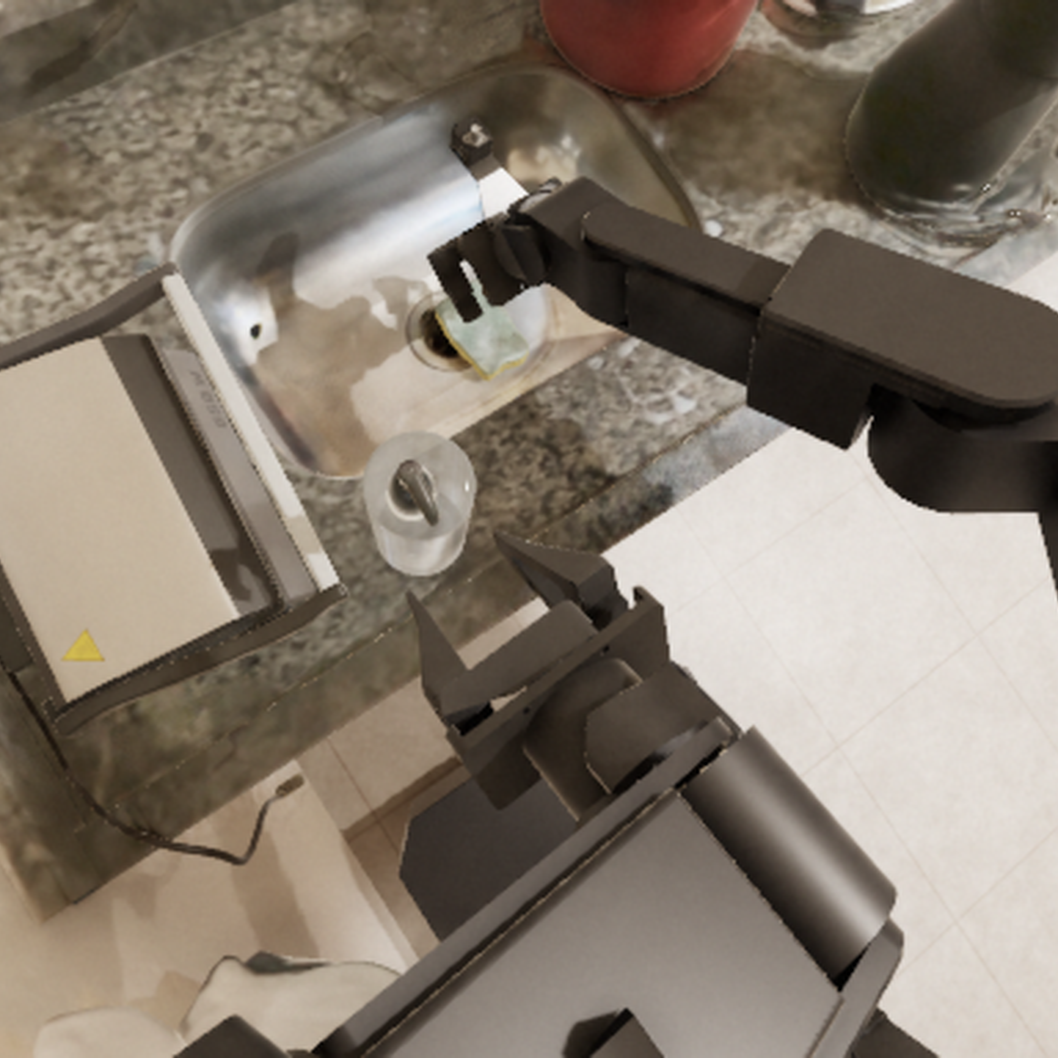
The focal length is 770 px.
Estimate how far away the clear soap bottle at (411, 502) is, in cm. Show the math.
True span ≈ 6.9 cm
Edge pixels: (366, 502), (473, 502)
Apparent span = 473 − 366 = 107 px
Distance from the camera = focal length × true span ÷ apparent span = 770 × 6.9 ÷ 107 = 49.7 cm
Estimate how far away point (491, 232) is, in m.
0.650
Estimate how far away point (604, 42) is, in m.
0.700
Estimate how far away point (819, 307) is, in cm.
44.9
